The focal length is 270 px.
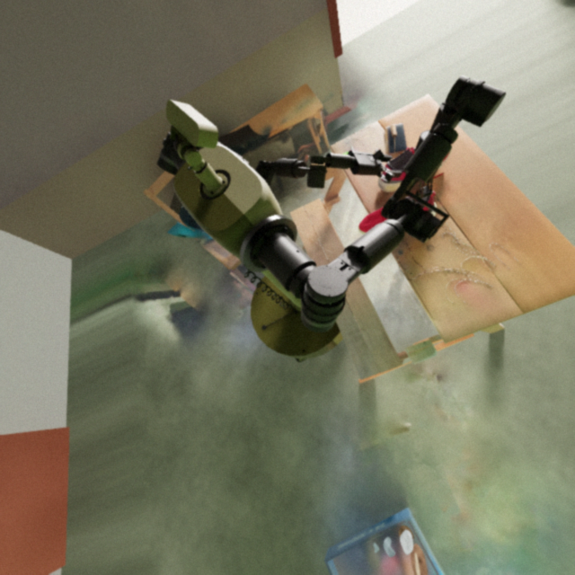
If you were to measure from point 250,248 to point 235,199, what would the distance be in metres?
0.121

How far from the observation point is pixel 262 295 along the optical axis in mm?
1610

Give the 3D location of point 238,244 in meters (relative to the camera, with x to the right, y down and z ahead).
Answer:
(-0.121, -0.105, 0.674)

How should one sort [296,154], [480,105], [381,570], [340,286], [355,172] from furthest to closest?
[296,154]
[381,570]
[355,172]
[480,105]
[340,286]

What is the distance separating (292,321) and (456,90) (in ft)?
3.744

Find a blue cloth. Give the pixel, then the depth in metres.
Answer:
[185, 230], 1.577 metres

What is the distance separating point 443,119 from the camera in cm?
67.3

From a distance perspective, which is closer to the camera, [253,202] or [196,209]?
[253,202]

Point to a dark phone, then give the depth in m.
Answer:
(400,148), 1.194 m

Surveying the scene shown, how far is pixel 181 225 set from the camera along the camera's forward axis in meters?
1.550

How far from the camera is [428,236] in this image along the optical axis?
26.00 inches

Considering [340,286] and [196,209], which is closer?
[340,286]

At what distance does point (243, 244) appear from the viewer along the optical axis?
25.30 inches

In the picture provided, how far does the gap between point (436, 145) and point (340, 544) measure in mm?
1766

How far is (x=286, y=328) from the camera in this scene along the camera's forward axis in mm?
1495

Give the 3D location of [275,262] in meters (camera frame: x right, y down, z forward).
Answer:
(-0.028, -0.057, 0.630)

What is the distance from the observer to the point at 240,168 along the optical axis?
68.6 centimetres

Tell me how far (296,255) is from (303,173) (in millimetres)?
526

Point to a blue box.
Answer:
(361, 539)

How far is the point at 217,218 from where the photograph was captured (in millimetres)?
652
